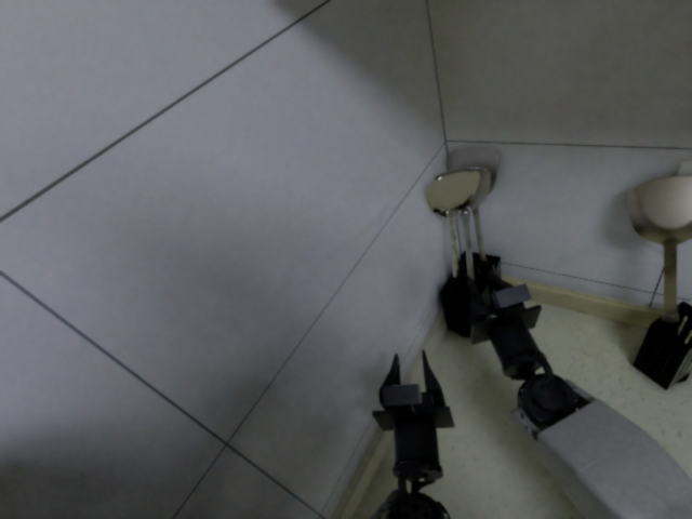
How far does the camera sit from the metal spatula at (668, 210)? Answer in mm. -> Looks like 559 millimeters.
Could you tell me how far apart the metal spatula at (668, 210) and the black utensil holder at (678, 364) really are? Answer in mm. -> approx 261 millimeters
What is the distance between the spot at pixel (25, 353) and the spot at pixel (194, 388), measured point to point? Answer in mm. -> Roughly 147 millimeters.
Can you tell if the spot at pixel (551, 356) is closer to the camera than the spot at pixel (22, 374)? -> No
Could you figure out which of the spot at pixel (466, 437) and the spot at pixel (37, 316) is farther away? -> It's the spot at pixel (466, 437).
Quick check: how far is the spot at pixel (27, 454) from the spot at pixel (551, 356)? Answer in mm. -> Approximately 818 millimeters.
